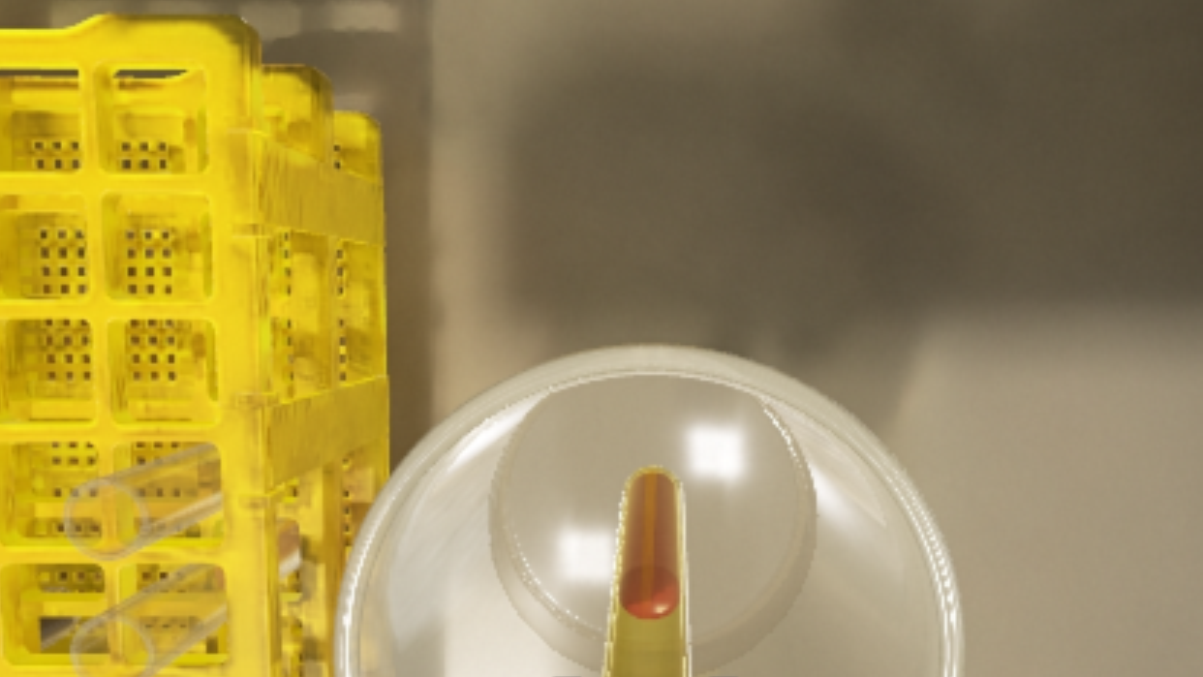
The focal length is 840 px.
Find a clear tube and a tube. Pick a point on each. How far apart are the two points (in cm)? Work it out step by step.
Clear tube: pixel (126, 518), depth ≈ 13.5 cm
Tube: pixel (658, 541), depth ≈ 13.9 cm
Offset across the image ≈ 8.5 cm
Depth offset = 13.9 - 13.5 = 0.4 cm
Total distance = √(offset across the image² + depth offset²) = √(8.5² + 0.4²) = 8.5 cm
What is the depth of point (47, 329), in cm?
19.6
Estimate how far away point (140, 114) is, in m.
0.19
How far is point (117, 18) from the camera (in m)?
0.13
